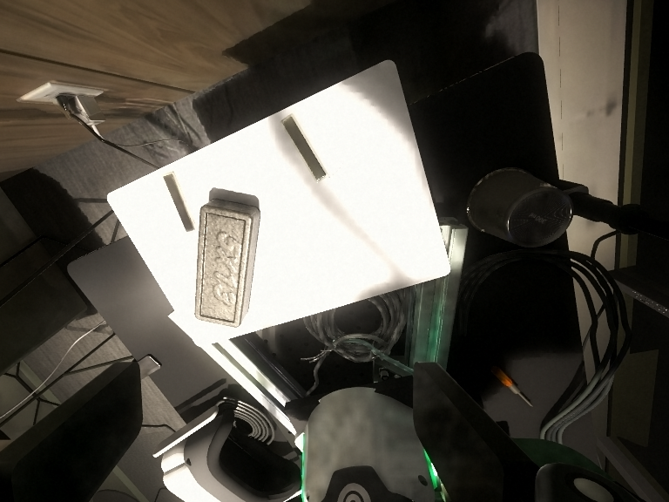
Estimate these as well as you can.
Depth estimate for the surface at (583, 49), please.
~93.6 cm

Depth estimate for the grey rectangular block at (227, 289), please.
~28.6 cm

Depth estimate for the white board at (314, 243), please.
~29.6 cm

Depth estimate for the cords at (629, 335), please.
~36.9 cm

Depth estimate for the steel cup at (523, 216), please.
~28.6 cm

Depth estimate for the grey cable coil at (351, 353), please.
~39.1 cm

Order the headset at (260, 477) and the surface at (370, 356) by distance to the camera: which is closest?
the surface at (370, 356)

